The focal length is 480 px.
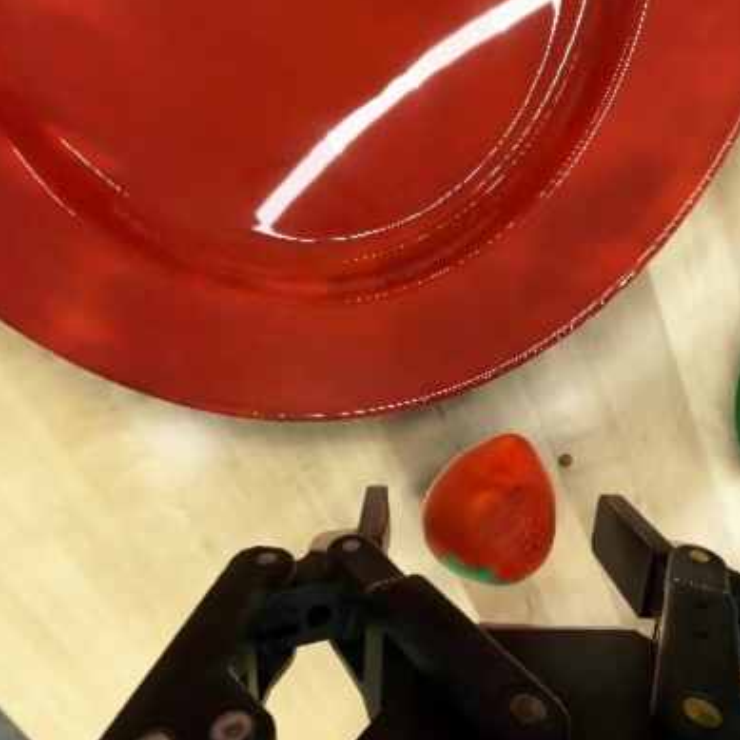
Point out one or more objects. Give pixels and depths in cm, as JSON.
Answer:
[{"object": "toy strawberry", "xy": [470, 533], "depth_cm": 13.3}]

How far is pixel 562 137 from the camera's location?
147 millimetres

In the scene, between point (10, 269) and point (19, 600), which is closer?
point (10, 269)

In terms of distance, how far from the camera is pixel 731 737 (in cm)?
5.2

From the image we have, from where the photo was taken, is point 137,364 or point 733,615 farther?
point 137,364

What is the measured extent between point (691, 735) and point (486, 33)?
17.2 cm

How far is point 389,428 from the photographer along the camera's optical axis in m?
0.17

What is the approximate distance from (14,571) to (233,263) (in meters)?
0.15

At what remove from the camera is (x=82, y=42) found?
0.16m

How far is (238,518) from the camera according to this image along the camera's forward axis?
183 mm

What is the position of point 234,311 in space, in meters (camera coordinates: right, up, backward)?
(-0.039, 0.015, -0.155)

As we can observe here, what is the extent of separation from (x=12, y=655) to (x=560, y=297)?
251 millimetres

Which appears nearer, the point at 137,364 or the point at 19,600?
the point at 137,364

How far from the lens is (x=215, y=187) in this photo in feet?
0.53

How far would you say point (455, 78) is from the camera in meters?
0.15

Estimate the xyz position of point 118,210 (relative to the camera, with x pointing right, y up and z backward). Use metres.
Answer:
(-0.072, 0.044, -0.161)

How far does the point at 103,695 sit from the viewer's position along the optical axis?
0.654 feet

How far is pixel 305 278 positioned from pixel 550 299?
7.5 cm
